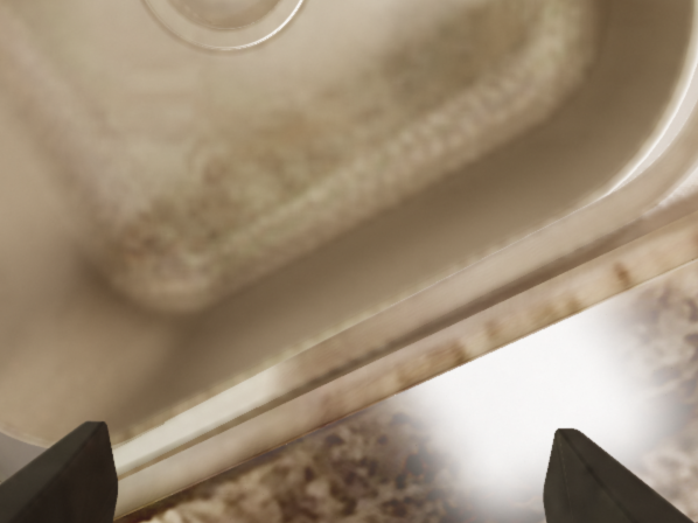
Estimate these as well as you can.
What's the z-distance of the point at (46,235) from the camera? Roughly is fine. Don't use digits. forty-three centimetres
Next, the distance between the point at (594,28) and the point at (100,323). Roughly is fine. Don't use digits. thirty-one centimetres
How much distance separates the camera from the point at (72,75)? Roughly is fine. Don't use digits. forty-six centimetres
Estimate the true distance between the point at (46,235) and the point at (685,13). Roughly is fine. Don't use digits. thirty-four centimetres
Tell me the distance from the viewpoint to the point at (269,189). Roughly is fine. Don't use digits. forty-six centimetres
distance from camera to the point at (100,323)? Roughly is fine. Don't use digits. forty-three centimetres
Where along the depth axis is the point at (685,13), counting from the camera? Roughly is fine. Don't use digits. twenty-six centimetres
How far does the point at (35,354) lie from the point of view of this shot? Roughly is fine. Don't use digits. thirty-nine centimetres
